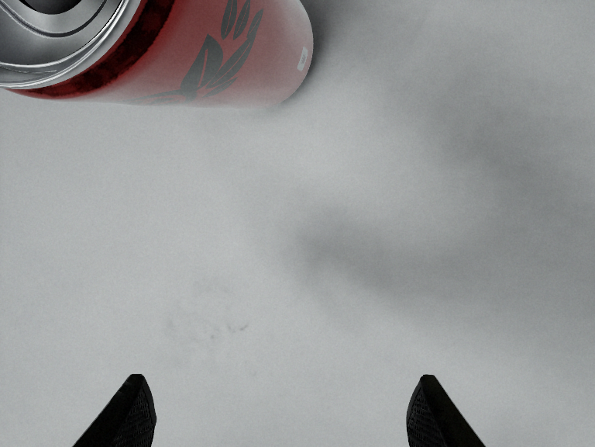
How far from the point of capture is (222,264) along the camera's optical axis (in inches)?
9.19

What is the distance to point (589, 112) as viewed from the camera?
18.3 cm

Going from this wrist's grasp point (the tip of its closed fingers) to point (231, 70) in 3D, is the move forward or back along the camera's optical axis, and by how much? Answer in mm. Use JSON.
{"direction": "back", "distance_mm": 21}

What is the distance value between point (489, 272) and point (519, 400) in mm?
75

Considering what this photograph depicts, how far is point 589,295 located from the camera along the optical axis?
202mm

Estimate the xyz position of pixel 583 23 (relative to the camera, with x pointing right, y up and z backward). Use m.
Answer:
(0.121, 0.084, -0.175)

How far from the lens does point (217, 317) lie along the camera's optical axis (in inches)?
9.55

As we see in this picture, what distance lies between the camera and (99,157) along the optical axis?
0.231 meters

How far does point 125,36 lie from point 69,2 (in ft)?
0.052

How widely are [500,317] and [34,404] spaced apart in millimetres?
304

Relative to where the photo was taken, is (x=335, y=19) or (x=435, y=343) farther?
(x=435, y=343)

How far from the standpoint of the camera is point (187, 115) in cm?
21.6

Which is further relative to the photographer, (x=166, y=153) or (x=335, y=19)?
(x=166, y=153)

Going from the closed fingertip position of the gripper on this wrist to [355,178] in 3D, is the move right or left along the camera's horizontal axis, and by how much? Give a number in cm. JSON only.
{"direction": "right", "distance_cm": 3.4}

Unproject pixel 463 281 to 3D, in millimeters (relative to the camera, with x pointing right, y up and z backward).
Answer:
(84, -29, -211)

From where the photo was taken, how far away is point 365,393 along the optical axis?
23.7 centimetres

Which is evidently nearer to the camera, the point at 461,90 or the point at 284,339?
the point at 461,90

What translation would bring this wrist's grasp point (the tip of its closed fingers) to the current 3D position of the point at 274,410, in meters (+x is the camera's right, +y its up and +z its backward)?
(-0.009, -0.061, -0.123)

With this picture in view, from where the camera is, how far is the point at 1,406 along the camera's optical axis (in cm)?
29.2

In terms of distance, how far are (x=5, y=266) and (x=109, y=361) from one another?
3.47 inches

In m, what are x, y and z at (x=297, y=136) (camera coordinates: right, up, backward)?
(0.000, 0.043, -0.208)

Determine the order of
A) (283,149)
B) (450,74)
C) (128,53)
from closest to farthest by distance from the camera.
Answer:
(128,53) → (450,74) → (283,149)

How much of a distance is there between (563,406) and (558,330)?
0.044 m

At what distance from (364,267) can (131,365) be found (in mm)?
161

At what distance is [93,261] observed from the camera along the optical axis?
0.248 meters

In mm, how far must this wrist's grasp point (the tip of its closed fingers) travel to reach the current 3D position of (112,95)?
96

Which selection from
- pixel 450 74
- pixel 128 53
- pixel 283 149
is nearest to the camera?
pixel 128 53
